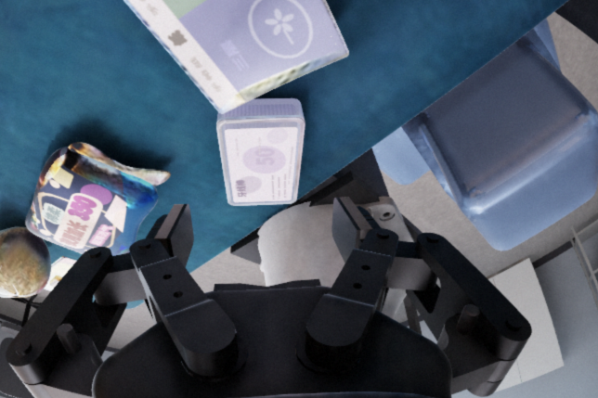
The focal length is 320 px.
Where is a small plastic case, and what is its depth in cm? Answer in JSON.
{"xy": [250, 155], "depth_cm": 21.9}
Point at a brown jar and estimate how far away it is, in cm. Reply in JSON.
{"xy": [12, 261], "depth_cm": 27.5}
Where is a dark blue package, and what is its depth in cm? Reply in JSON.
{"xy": [88, 218], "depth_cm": 24.7}
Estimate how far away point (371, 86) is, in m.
0.20
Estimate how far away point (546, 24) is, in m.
0.42
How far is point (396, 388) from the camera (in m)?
0.05
